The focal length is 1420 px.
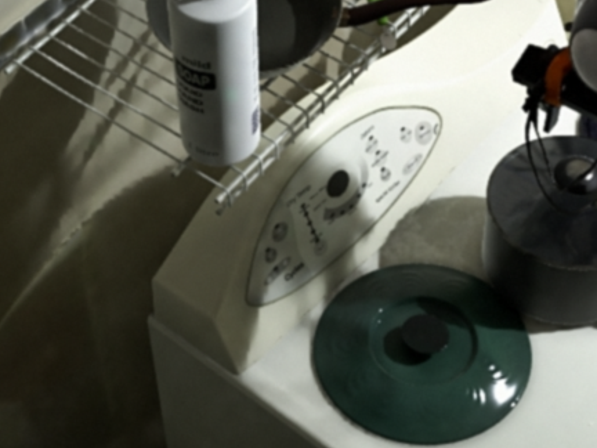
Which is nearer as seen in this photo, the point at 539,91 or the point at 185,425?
the point at 539,91

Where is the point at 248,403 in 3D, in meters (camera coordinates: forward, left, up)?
(1.614, 0.057, -0.203)

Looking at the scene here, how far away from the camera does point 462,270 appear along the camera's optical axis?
1.70 m

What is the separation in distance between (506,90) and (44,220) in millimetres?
609

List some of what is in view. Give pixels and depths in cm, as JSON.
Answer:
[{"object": "green pot lid", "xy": [466, 349], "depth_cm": 160.9}, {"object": "white tall bottle", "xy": [207, 72], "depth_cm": 128.2}, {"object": "dark grey pot", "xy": [554, 303], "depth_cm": 160.5}]

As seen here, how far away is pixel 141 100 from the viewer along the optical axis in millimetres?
1795

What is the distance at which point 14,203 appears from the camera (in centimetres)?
167.2

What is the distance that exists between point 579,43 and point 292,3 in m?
0.40

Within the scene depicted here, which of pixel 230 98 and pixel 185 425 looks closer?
pixel 230 98

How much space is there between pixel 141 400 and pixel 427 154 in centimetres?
72.7

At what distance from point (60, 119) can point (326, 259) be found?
1.166 ft

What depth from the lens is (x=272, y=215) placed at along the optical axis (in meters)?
1.59

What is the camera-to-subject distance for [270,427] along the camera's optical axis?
1.62 m

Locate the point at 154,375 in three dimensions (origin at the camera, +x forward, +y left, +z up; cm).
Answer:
(222.4, 22.7, -23.8)

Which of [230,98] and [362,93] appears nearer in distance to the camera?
[230,98]

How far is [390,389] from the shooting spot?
5.154 feet

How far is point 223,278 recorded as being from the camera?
156.7cm

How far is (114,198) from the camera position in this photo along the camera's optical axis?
1.86 meters
